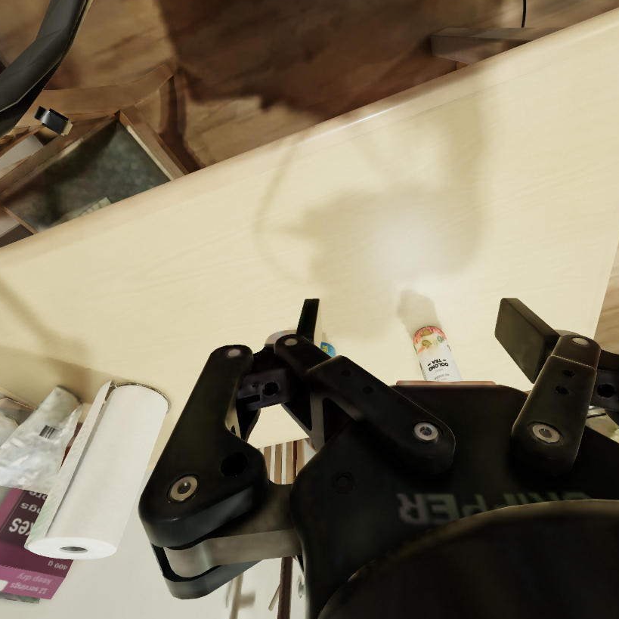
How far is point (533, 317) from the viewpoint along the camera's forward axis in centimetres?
12.3

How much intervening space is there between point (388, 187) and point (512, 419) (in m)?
0.427

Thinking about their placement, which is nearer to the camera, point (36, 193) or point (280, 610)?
point (36, 193)

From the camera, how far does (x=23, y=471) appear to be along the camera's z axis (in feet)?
2.441

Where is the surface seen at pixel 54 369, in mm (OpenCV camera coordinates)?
(-535, 123, 755)

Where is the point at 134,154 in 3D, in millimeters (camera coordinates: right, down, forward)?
(-395, -362, 761)

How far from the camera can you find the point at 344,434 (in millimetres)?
79

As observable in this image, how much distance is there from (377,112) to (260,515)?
439 mm

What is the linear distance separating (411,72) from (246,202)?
0.869m

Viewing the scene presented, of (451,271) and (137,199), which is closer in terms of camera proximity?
(137,199)

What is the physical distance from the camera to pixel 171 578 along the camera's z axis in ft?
0.237

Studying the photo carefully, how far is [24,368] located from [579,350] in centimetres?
95.2

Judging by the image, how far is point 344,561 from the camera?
0.056 m

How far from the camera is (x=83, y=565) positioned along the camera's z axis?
900 mm

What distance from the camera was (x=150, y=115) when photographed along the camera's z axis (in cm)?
108.0

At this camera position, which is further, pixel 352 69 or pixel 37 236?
pixel 352 69

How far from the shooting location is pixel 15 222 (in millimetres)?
959
